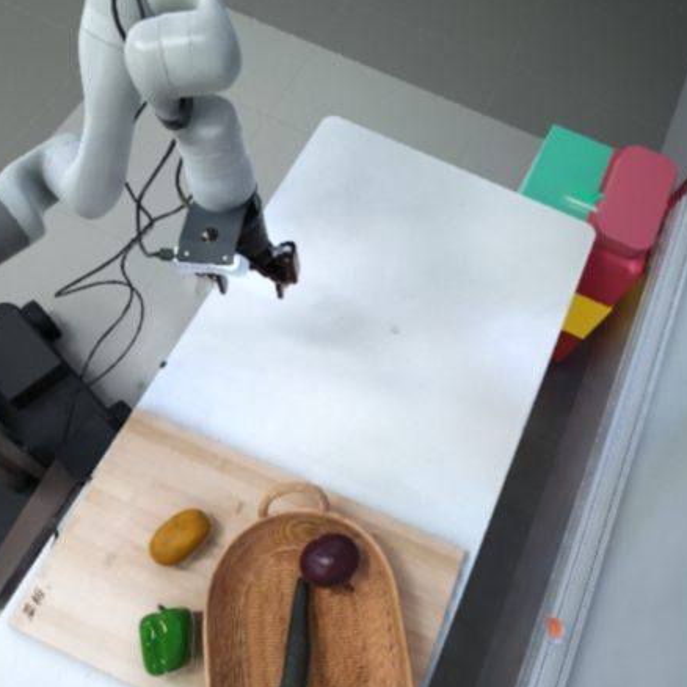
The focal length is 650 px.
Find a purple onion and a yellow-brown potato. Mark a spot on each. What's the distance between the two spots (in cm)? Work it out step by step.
Purple onion: pixel (330, 565), depth ~ 89.2 cm
Yellow-brown potato: pixel (184, 537), depth ~ 93.1 cm
Gap in the image plane ~ 21.0 cm
Depth gap = 93.1 - 89.2 = 3.9 cm
Straight-line distance = sqrt(gap in the image plane**2 + depth gap**2) = sqrt(21.0**2 + 3.9**2) = 21.4 cm
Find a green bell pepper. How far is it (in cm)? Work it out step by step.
Location: (171, 628)
Opposite edges: (139, 640), (194, 640)
Size in the image = 194 - 139 = 55 px
Actual size ~ 7.2 cm
Distance = focal length * actual size / size in the image = 650 * 7.2 / 55 = 85.1 cm
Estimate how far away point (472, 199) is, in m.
1.298
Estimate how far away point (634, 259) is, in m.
1.378
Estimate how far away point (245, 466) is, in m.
1.032
